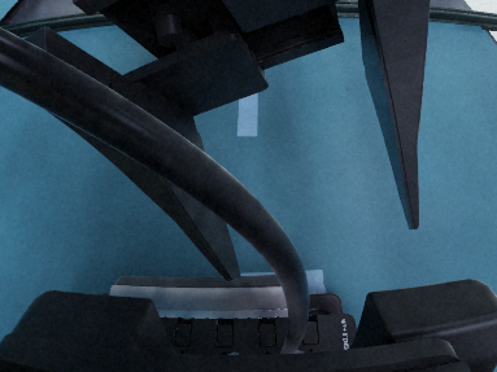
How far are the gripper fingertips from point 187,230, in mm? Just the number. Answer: 65
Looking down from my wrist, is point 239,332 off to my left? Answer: Yep.
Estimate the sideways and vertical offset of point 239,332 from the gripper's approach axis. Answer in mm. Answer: left: 13, then down: 11
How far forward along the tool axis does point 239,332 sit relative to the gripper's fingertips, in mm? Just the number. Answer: 27
